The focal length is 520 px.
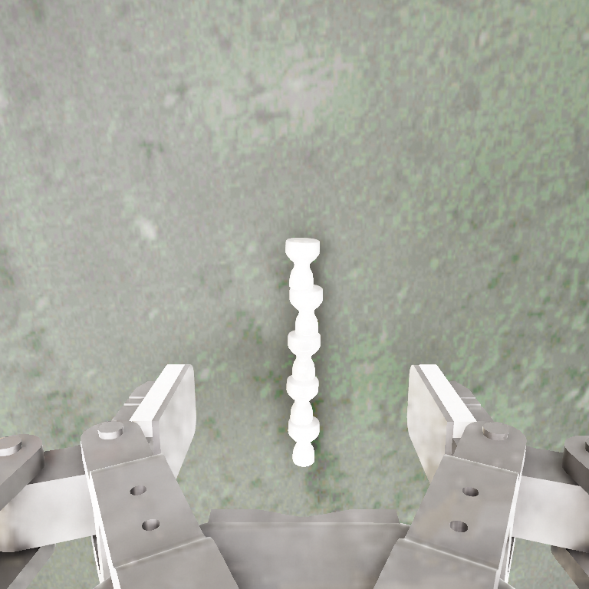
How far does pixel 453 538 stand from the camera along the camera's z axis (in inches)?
2.79

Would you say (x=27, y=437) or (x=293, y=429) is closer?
(x=27, y=437)

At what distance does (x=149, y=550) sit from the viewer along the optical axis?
6.9cm

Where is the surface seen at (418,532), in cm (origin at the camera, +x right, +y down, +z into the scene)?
(1.7, 3.3, 7.2)

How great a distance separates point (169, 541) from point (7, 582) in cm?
4.7

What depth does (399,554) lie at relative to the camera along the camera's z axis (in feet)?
0.212

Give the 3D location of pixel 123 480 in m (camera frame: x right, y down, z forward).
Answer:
(-0.028, 0.030, 0.084)

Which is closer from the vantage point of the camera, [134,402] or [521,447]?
[521,447]

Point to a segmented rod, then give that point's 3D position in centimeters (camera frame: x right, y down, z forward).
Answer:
(307, 332), at (0.4, 1.2, 17.2)

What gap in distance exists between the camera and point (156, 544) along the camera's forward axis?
0.070 metres

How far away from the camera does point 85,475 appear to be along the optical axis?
103mm

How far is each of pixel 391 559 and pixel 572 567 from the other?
60mm

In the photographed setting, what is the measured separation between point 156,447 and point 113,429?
0.045 feet

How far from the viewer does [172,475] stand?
3.36 inches

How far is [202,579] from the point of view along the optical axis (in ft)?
0.199

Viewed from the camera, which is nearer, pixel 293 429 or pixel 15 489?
pixel 15 489

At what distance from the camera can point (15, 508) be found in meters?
0.100
